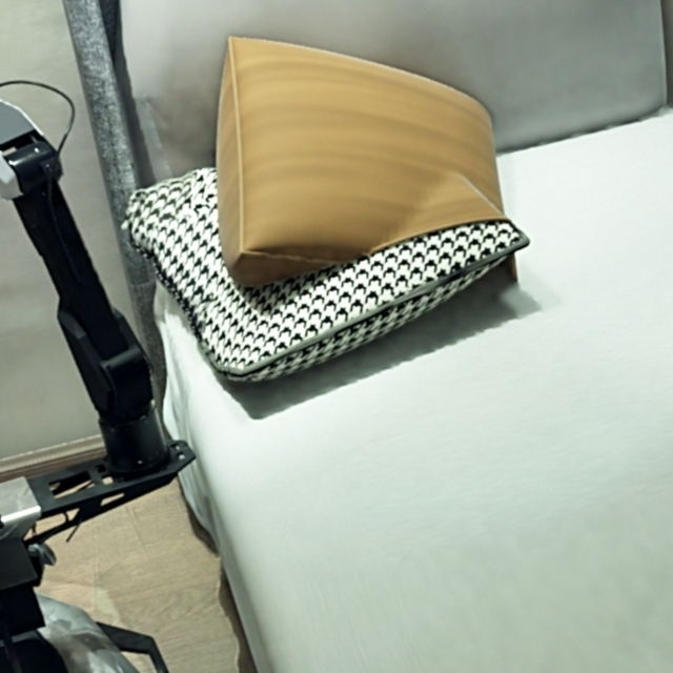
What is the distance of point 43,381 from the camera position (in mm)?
4116

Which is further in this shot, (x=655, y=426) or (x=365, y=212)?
(x=365, y=212)

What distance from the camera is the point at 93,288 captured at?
3.264 m

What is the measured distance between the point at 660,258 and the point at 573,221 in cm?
17.5

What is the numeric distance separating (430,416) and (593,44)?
0.807 meters

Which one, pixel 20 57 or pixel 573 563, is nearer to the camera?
pixel 573 563

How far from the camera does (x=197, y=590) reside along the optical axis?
12.895ft

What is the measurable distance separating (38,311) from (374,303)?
0.881 m

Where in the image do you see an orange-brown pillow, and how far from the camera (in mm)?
(290, 212), 3379 mm

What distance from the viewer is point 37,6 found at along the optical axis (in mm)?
3766

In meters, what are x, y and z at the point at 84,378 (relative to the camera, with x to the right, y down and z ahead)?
(-0.341, 0.056, 3.283)

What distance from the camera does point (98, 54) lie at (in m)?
3.591

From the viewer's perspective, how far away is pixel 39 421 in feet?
13.631

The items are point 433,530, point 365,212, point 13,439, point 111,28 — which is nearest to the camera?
point 433,530

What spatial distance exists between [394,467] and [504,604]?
325 millimetres

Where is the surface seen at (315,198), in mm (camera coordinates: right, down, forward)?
(-29, -194, 3402)

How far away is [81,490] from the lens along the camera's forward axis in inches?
129.96

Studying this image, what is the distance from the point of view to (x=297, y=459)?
3229 millimetres
